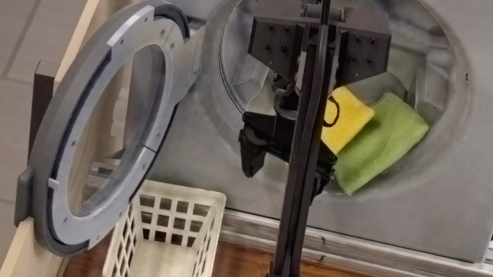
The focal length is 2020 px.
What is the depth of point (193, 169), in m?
1.982
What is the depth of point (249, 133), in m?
1.888
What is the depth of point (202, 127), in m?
1.944
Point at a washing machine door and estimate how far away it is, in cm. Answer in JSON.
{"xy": [124, 69], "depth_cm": 175.1}
